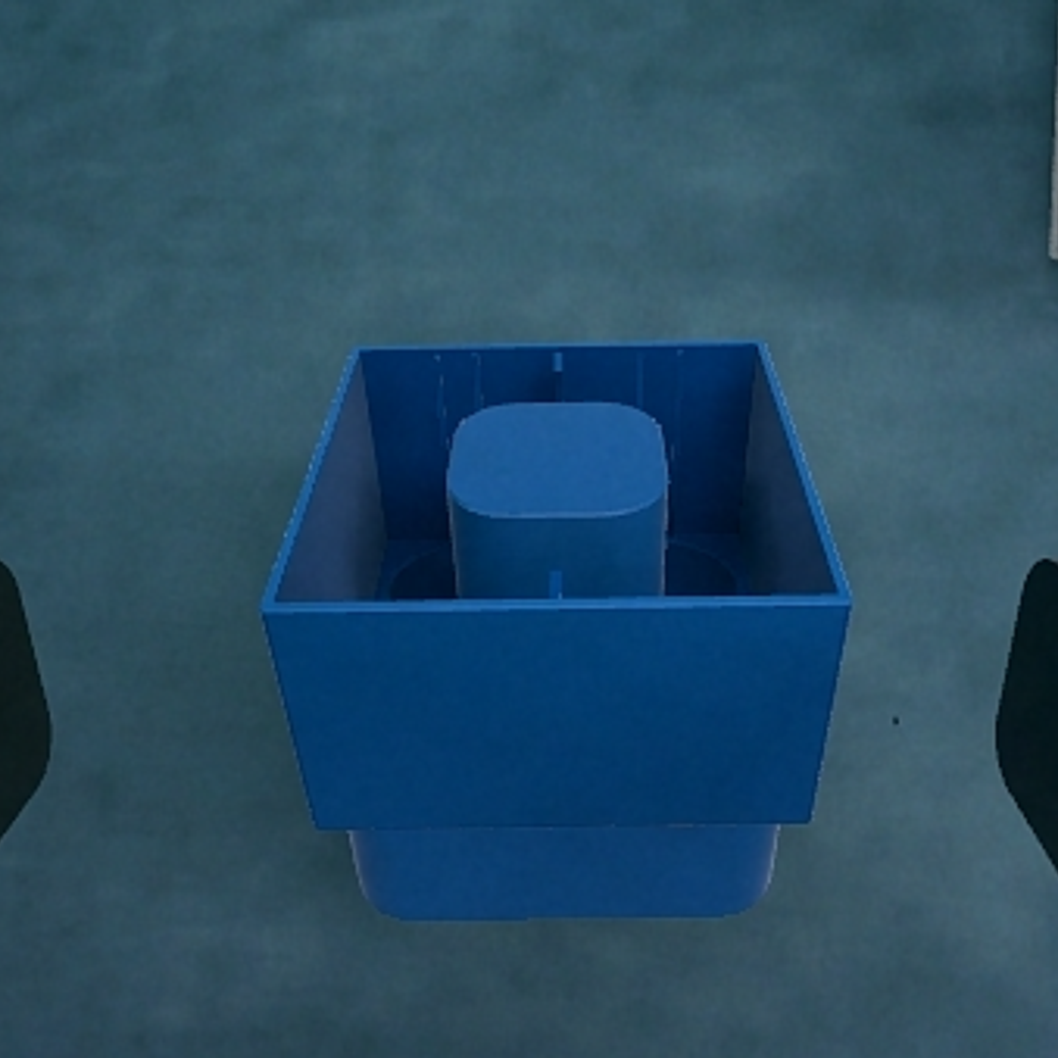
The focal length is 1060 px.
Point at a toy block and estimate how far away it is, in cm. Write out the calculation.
Location: (588, 697)
Edges: (265, 635), (848, 626)
Size in the image = sqrt((848 - 265)**2 + (635 - 626)**2) = 583 px
Physical size ~ 6.2 cm
Depth = focal length * physical size / size in the image = 1060 * 6.2 / 583 = 11.3 cm
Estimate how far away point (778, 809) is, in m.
0.131
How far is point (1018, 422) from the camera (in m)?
0.211
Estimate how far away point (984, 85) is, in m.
0.226
